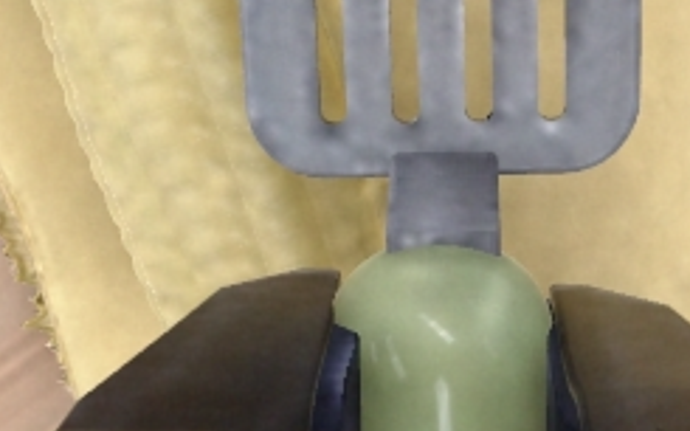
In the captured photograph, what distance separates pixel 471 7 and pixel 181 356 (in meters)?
0.094

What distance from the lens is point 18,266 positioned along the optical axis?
8.38 inches

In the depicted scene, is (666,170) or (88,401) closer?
(88,401)

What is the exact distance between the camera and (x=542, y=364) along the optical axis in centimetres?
12.8

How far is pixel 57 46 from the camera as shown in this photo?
0.177 meters

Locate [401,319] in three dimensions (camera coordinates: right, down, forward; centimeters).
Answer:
(0.4, 0.8, 12.4)

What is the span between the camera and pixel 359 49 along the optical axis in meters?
0.135

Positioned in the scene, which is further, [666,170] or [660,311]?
[666,170]

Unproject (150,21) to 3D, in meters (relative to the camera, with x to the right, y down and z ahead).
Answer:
(-0.020, -0.020, 0.167)

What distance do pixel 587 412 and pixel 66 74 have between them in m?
0.092

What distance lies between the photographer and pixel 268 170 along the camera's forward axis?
0.170 meters

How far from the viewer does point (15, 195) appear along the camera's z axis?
20.7cm

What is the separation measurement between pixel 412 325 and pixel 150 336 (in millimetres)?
92

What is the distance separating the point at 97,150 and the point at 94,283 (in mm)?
38

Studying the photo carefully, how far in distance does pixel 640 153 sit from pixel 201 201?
5.9 centimetres

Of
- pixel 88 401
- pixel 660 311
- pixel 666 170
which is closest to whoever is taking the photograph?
pixel 88 401

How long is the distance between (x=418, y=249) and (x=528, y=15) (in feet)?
0.071

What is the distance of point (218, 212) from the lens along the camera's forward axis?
0.171 m

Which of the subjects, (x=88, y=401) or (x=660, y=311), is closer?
(x=88, y=401)

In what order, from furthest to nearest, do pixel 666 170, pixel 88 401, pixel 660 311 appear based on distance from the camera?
pixel 666 170 > pixel 660 311 > pixel 88 401

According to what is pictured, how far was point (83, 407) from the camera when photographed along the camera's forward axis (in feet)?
0.356

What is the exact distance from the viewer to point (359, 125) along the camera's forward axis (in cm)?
13.7

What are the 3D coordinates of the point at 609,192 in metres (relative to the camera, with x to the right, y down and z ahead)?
(0.033, -0.003, 0.202)
